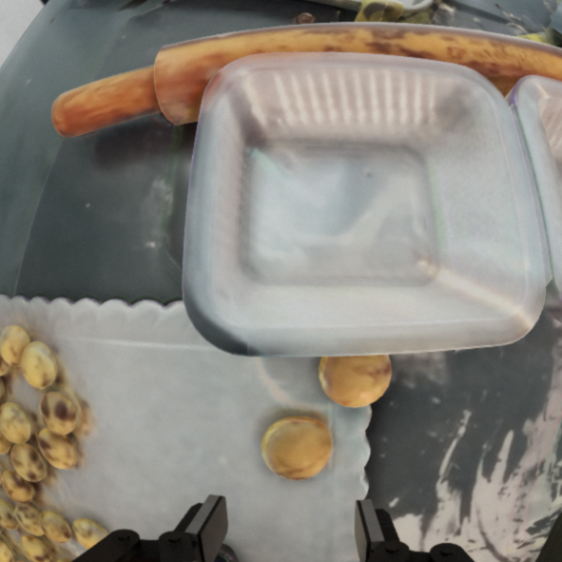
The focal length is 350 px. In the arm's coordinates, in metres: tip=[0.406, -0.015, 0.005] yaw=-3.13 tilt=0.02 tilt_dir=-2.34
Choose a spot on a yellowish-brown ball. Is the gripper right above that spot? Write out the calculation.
Yellowish-brown ball: at (311, 444)
Spot straight below the gripper: (294, 480)
Error right in the image ~ 0.009 m
Error up in the image ~ 0.025 m
Image right, in the arm's axes = (cos(yaw), sin(yaw)) = (cos(-3.13), sin(-3.13)) = (-1.000, -0.012)
Image up, in the arm's axes = (-sin(yaw), cos(yaw)) = (0.012, -1.000)
Move = error right * image right + error up * image up = 0.009 * (-1.000, -0.012) + 0.025 * (0.012, -1.000) = (-0.009, -0.025) m
Goal = tip + move = (0.406, -0.015) + (-0.009, -0.025) = (0.397, -0.040) m
Distance to move = sqrt((-0.009)**2 + (-0.025)**2) = 0.027 m
Lined up (within 0.02 m)? 0.027 >= 0.02, so no
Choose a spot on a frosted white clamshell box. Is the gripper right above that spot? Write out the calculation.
Frosted white clamshell box: at (397, 153)
Spot straight below the gripper: (294, 480)
Error right in the image ~ 0.061 m
Error up in the image ~ 0.190 m
Image right, in the arm's axes = (cos(yaw), sin(yaw)) = (cos(-3.13), sin(-3.13)) = (-1.000, -0.012)
Image up, in the arm's axes = (-sin(yaw), cos(yaw)) = (0.012, -1.000)
Move = error right * image right + error up * image up = 0.061 * (-1.000, -0.012) + 0.190 * (0.012, -1.000) = (-0.059, -0.191) m
Goal = tip + move = (0.406, -0.015) + (-0.059, -0.191) = (0.347, -0.206) m
Distance to move = sqrt((-0.059)**2 + (-0.191)**2) = 0.200 m
Lined up (within 0.02 m)? 0.200 >= 0.02, so no
